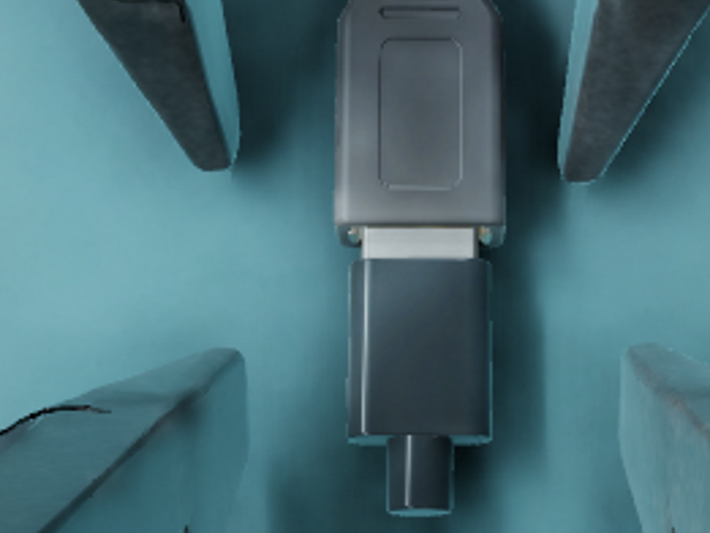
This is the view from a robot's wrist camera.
Input: Let me check the distance from the dark grey usb connector at x=406, y=159 to point x=53, y=197. I need it in mm.
Output: about 39 mm
Input: What distance separates point x=295, y=485 from point x=591, y=88? I need it in mm.
Output: about 50 mm
Input: Looking at this photo, what's the depth of the dark grey usb connector at x=406, y=159? I need it in mm.
Output: about 174 mm
Input: From this vantage point, how far off is point x=567, y=316? I need it in mm.
Output: about 179 mm
